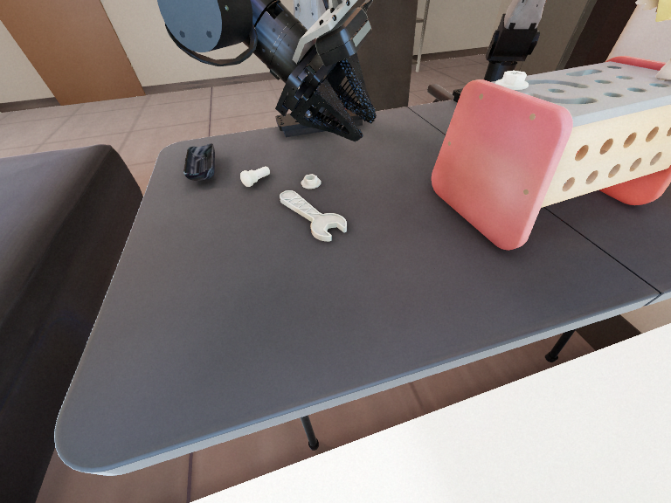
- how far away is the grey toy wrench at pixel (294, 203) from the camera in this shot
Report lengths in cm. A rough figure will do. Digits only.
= 42
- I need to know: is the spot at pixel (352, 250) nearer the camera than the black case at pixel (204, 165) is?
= yep
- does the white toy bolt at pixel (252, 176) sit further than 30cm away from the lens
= yep
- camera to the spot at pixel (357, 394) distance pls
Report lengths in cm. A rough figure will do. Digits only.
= 25
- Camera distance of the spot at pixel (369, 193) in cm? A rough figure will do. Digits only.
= 44
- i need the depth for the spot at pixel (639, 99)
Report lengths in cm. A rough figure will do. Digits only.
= 27
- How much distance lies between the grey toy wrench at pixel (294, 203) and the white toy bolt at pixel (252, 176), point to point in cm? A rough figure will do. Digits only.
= 10
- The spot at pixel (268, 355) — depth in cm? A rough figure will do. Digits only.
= 26
